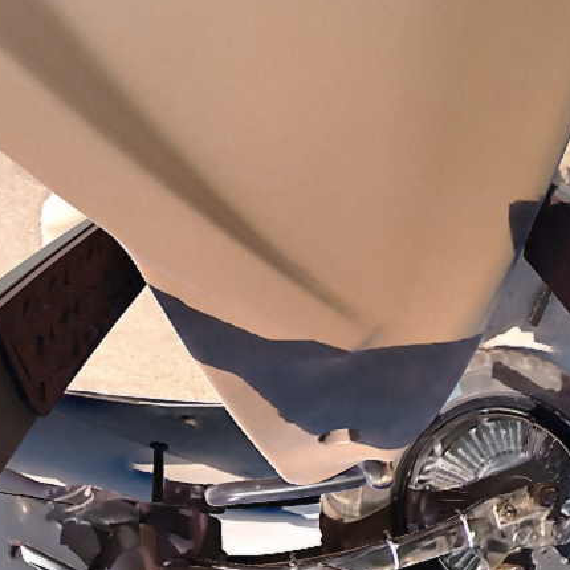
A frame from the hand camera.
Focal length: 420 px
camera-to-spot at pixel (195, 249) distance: 6 cm
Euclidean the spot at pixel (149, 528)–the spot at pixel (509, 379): 43 cm
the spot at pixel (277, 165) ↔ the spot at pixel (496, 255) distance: 5 cm
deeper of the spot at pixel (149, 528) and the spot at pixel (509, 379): the spot at pixel (509, 379)
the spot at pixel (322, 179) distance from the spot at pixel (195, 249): 2 cm
